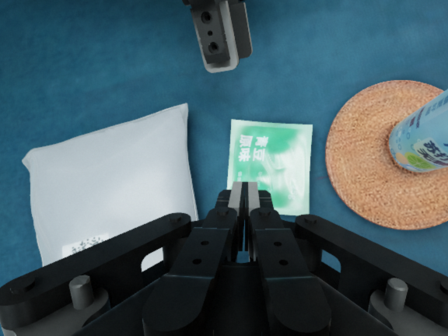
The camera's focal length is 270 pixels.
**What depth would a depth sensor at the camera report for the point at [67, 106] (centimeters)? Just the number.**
32.7

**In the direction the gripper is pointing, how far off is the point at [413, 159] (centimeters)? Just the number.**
9.3

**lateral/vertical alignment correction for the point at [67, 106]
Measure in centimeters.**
21.5 left, then 3.6 up

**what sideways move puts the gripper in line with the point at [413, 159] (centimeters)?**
14.8 right

